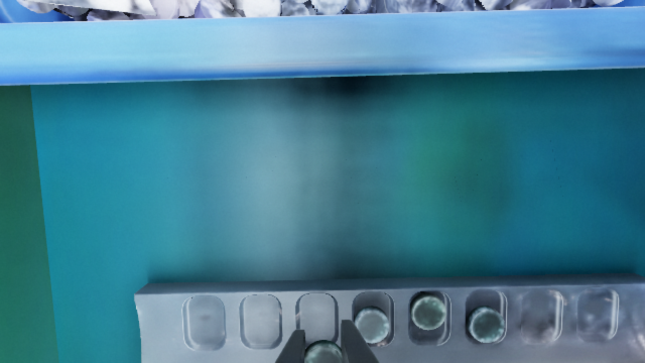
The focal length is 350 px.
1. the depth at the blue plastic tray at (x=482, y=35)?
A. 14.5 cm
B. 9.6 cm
B
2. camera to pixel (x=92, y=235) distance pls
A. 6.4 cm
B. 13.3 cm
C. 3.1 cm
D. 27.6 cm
B
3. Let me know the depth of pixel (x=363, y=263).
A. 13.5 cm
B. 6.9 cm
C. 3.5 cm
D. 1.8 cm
A
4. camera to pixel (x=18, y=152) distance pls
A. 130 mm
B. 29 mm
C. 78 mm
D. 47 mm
A
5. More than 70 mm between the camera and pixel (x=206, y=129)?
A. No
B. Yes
B
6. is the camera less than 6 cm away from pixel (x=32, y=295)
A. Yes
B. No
B
